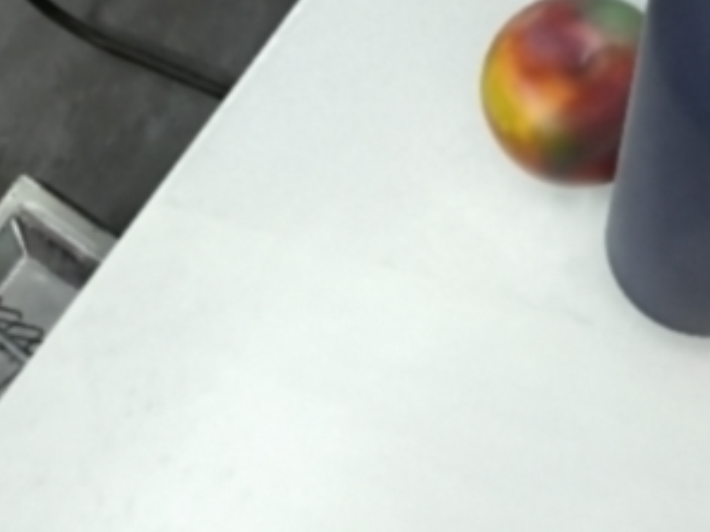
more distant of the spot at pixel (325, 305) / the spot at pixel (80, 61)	The spot at pixel (80, 61).
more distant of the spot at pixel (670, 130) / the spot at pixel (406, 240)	The spot at pixel (406, 240).
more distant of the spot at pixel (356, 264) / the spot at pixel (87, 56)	The spot at pixel (87, 56).
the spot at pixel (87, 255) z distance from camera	1098 millimetres.
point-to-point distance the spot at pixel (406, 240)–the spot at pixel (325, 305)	40 millimetres.
